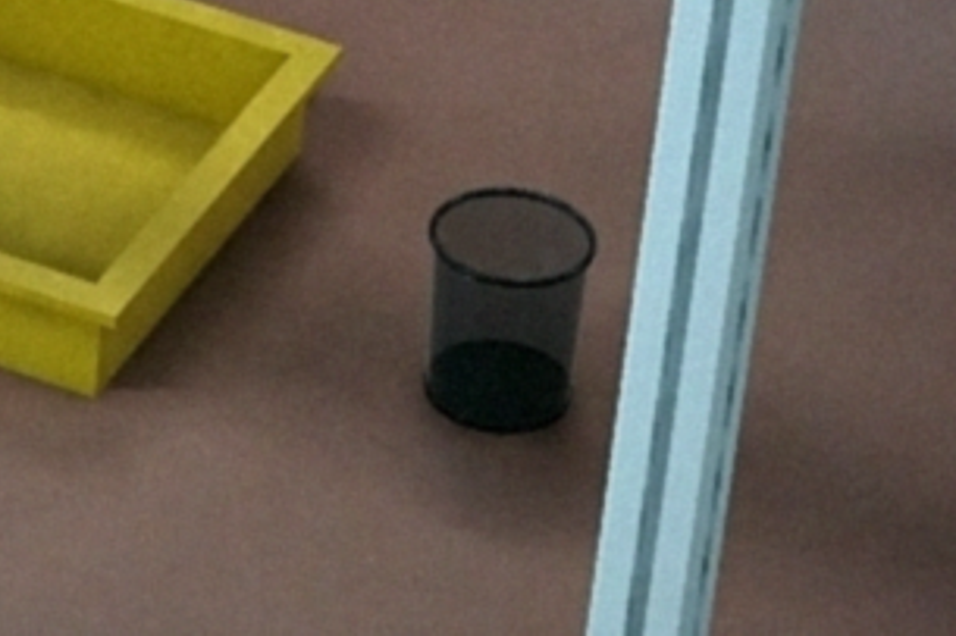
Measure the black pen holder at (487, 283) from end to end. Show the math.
True span ≈ 13.2 cm
Edges: (505, 435), (515, 188)
Span in the image = √((515 − 505)² + (435 − 188)²) = 247 px
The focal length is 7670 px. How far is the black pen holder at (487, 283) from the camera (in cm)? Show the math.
Depth = focal length × true span ÷ span in the image = 7670 × 13.2 ÷ 247 = 409.9 cm
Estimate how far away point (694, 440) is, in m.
3.07
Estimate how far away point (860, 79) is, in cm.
441.0
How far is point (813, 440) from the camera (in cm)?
411.3
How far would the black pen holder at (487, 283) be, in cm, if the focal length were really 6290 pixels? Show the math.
Depth = focal length × true span ÷ span in the image = 6290 × 13.2 ÷ 247 = 336.1 cm
